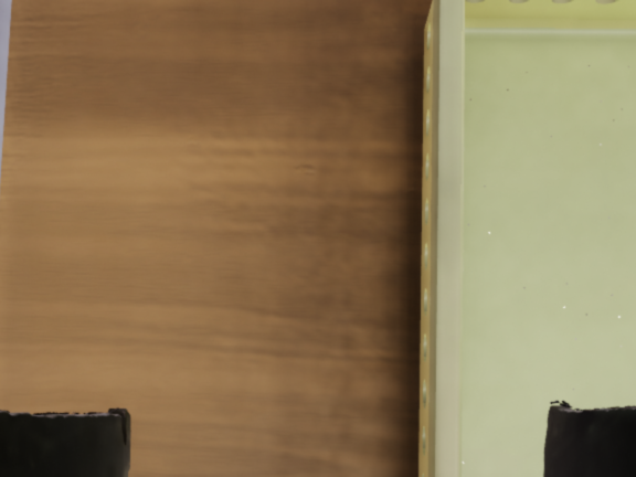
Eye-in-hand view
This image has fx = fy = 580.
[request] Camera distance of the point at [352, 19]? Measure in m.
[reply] 0.224 m
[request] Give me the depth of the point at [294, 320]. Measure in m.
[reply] 0.215 m
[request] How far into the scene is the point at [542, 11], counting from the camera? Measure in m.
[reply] 0.209 m
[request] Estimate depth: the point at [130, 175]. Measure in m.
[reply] 0.221 m
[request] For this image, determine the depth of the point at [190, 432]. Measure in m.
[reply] 0.213 m
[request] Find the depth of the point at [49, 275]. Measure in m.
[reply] 0.218 m
